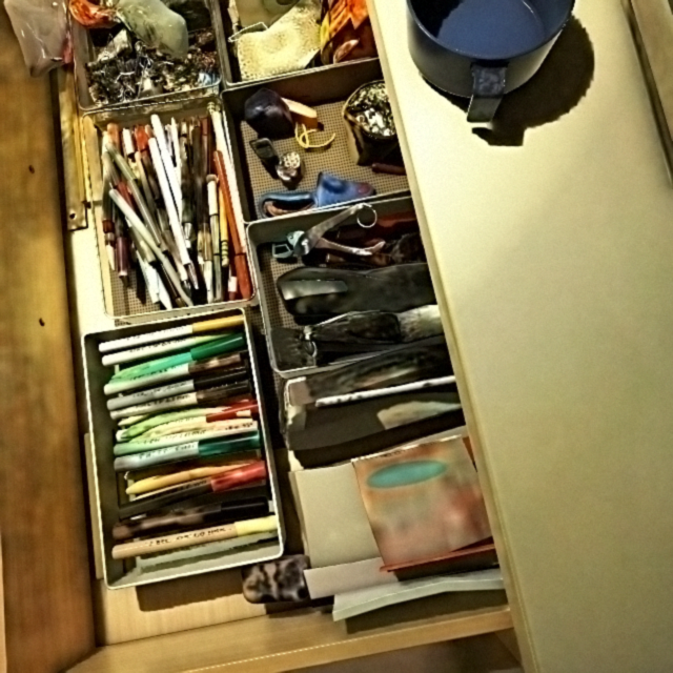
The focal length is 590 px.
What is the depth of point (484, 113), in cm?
38.9
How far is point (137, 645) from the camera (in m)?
0.509
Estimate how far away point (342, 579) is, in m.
0.488
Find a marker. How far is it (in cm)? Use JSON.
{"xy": [197, 488], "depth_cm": 51.4}
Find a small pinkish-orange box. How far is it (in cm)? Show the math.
Pixel: (428, 493)
Opposite edges: (410, 446), (436, 560)
Apparent size = √((436 − 410)² + (560 − 446)²) = 117 px
Real size ≈ 8.9 cm
Depth = focal length × real size ÷ apparent size = 590 × 8.9 ÷ 117 = 44.9 cm
